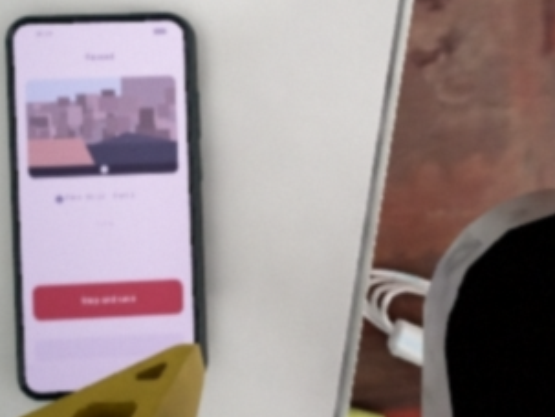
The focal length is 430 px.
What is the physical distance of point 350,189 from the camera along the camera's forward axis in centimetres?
18.7

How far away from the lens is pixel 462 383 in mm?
20

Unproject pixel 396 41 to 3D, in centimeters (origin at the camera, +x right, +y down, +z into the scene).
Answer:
(5.6, -7.9, 18.6)

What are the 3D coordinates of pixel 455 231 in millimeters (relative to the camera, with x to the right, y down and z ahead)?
(135, 14, 314)

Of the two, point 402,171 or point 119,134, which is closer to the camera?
point 119,134

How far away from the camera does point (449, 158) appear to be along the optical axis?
1.005 feet

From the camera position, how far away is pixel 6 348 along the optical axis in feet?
0.688

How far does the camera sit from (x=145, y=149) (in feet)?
0.599

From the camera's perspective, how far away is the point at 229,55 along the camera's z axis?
0.183 meters

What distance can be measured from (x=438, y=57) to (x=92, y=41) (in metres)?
0.232

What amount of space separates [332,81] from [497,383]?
174 mm

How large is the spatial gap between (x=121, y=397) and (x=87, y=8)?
16.0cm

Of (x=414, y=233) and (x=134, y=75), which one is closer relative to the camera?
(x=134, y=75)

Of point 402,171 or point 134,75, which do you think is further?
point 402,171

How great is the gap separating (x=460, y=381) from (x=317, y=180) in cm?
16.9

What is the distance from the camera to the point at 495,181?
306 millimetres

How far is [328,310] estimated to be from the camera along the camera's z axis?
196 millimetres
